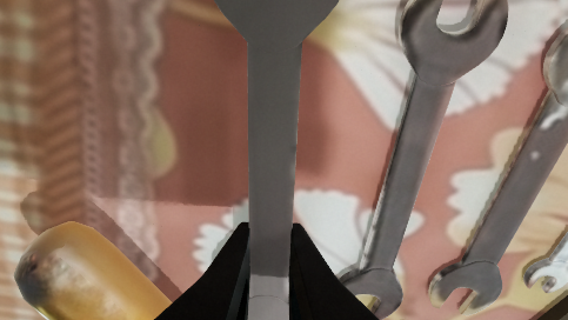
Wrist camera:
1. Is the silver wrench at [559, 267] on the gripper's line, within 4.6 centimetres? Answer yes or no.
no
2. Please report the distance between the fingertips and the dark wrench at [480, 259].
7.6 centimetres
3. how far sideways is the gray wrench at [469, 45] from the tool tip
right by 5.1 centimetres
